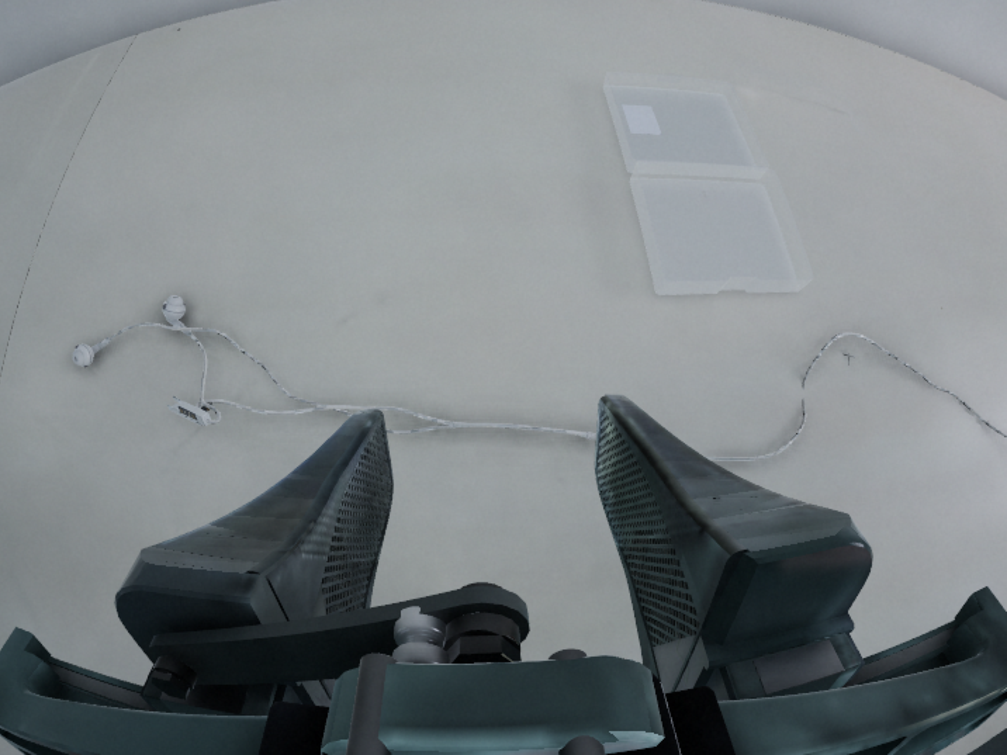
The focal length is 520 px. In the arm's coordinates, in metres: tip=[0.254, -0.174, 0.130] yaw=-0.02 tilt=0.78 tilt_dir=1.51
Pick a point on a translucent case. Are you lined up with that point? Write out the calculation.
Translucent case: pixel (737, 217)
Where the gripper would land if lowered vertically: (484, 488)
Offset right in the image ≈ 0.182 m
Offset up in the image ≈ 0.163 m
Image right, in the arm's axes = (cos(yaw), sin(yaw)) = (cos(-0.02), sin(-0.02)) = (1.000, -0.020)
Image up, in the arm's axes = (-sin(yaw), cos(yaw)) = (0.020, 1.000)
Move = offset right · image right + offset up · image up = 0.182 · (1.000, -0.020) + 0.163 · (0.020, 1.000) = (0.185, 0.159) m
Target = tip + move = (0.254, -0.174) + (0.185, 0.159) = (0.439, -0.015) m
Length of the move = √(0.185² + 0.159²) = 0.244 m
Lined up (within 0.02 m)? 0.244 ≥ 0.02, so no
